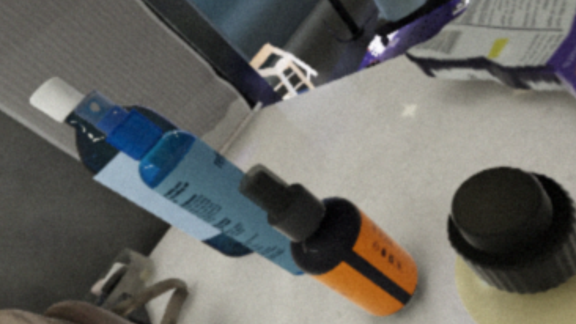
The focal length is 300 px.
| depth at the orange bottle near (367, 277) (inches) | 6.4 |
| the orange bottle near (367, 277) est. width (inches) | 1.7 |
